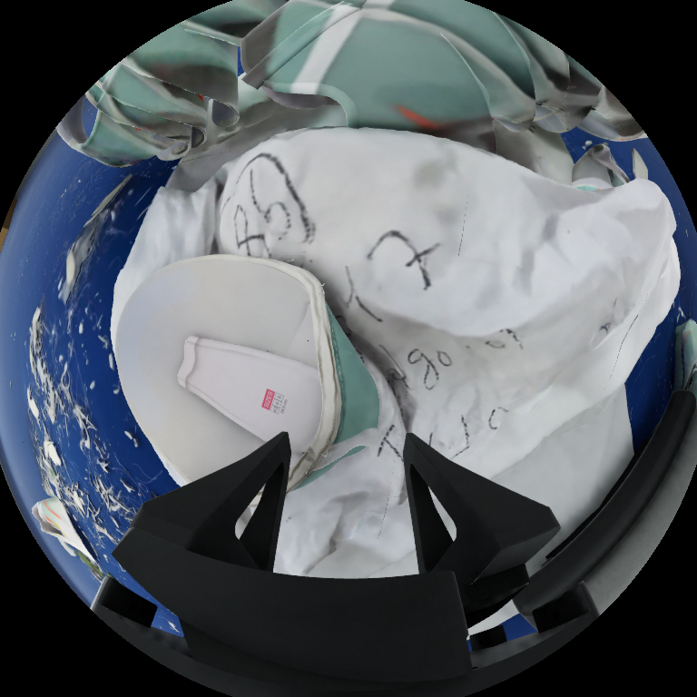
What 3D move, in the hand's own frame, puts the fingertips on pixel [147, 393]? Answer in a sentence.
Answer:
The gripper should go 21.9 cm left, 4.0 cm down and 9.1 cm forward.
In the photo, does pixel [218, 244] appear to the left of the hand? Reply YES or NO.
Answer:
YES.
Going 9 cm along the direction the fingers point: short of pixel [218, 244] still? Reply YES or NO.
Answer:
YES.
